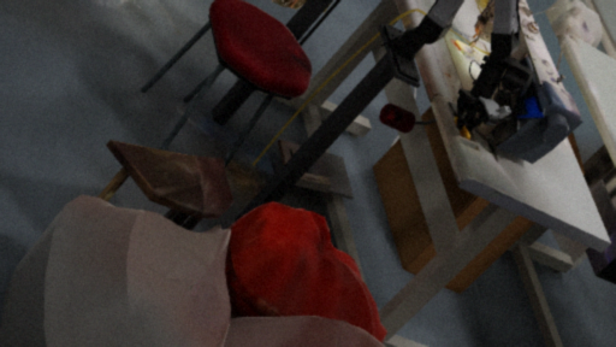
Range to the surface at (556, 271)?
606 cm

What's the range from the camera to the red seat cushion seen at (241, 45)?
471 cm

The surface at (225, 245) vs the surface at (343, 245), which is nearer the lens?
The surface at (225, 245)

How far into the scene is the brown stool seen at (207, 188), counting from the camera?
435 cm

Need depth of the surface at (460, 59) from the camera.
479 cm

